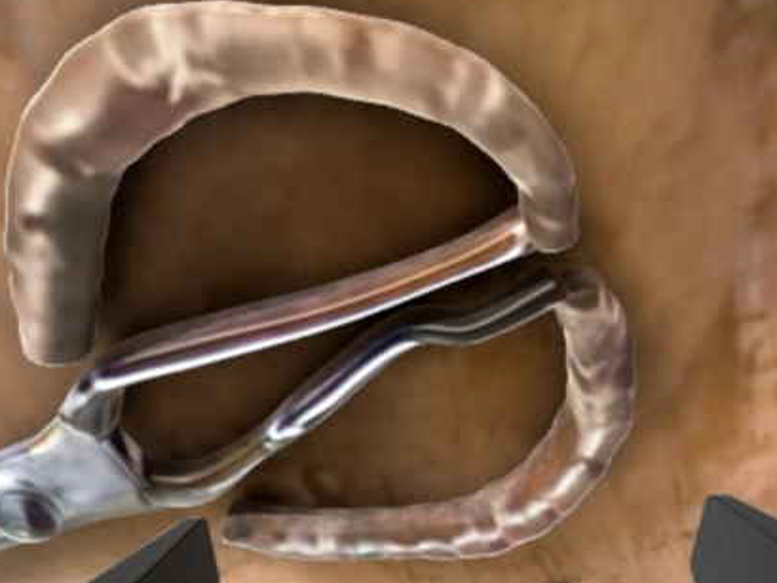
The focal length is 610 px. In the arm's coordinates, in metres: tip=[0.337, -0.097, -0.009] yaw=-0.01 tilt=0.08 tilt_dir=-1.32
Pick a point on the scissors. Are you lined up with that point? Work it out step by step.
Scissors: pixel (59, 225)
Spot straight below the gripper: (441, 356)
Error right in the picture: about -0.063 m
Error up in the picture: about 0.035 m
Picture right, in the arm's axes = (cos(yaw), sin(yaw)) = (cos(-0.01), sin(-0.01)) = (1.000, -0.010)
Picture up, in the arm's axes = (-sin(yaw), cos(yaw)) = (0.010, 1.000)
Move = error right * picture right + error up * picture up = -0.063 * (1.000, -0.010) + 0.035 * (0.010, 1.000) = (-0.063, 0.036) m
Target = tip + move = (0.337, -0.097) + (-0.063, 0.036) = (0.274, -0.061) m
Length of the move = sqrt((-0.063)^2 + 0.036^2) = 0.073 m
Lined up (within 0.02 m)? 0.073 >= 0.02, so no
